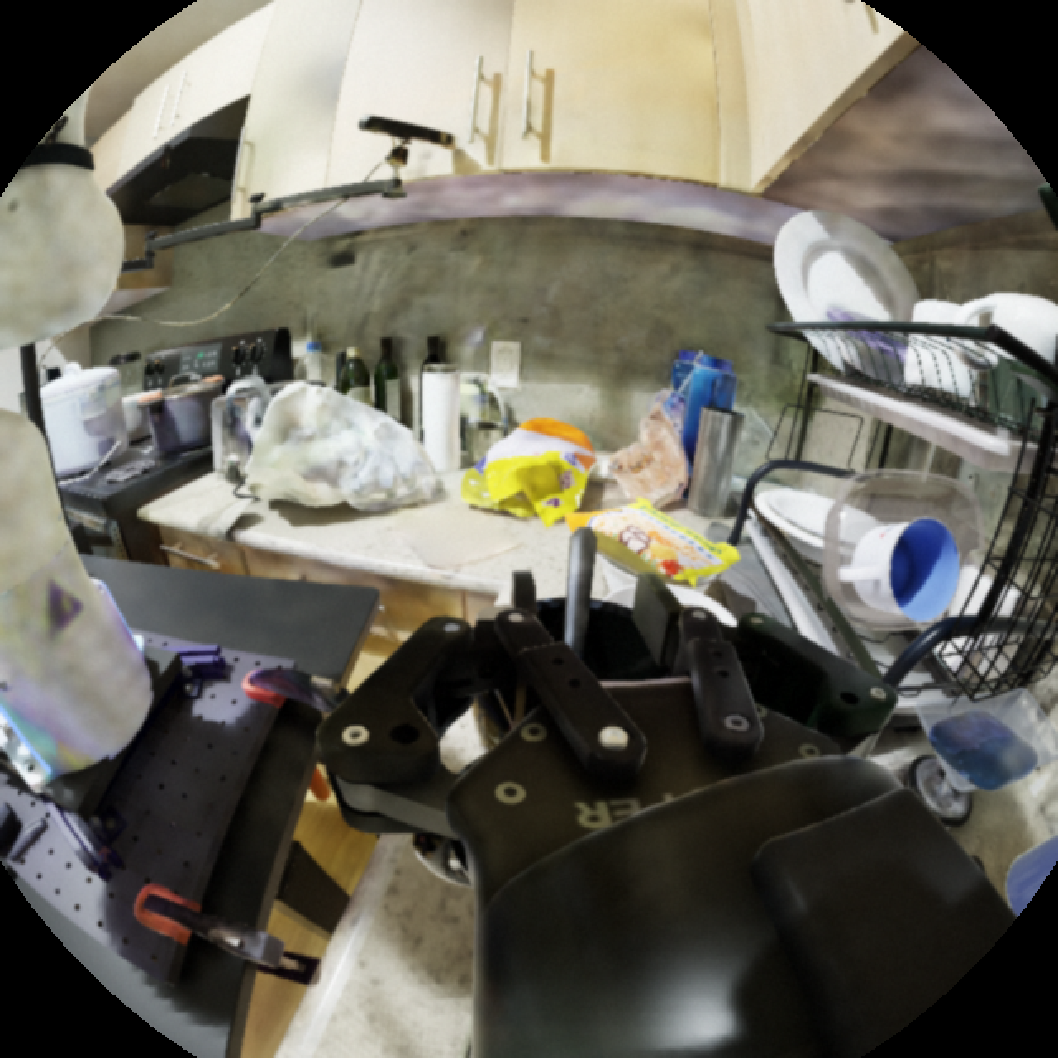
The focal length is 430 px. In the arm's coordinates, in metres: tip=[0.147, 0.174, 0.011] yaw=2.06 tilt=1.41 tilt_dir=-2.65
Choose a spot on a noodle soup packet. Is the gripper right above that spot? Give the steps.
Noodle soup packet: at (630, 533)
Going straight down, the gripper lands at: (568, 686)
Offset right in the image ≈ 0.088 m
Offset up in the image ≈ 0.212 m
Image right, in the arm's axes = (cos(yaw), sin(yaw)) = (cos(2.06), sin(2.06)) = (-0.470, 0.883)
Image up, in the arm's axes = (-sin(yaw), cos(yaw)) = (-0.883, -0.470)
Move = offset right · image right + offset up · image up = 0.088 · (-0.470, 0.883) + 0.212 · (-0.883, -0.470) = (-0.229, -0.022) m
New position = tip + move = (0.147, 0.174) + (-0.229, -0.022) = (-0.082, 0.152) m
Distance to move = √((-0.229)² + (-0.022)²) = 0.230 m
Lined up (within 0.02 m)? 0.230 ≥ 0.02, so no
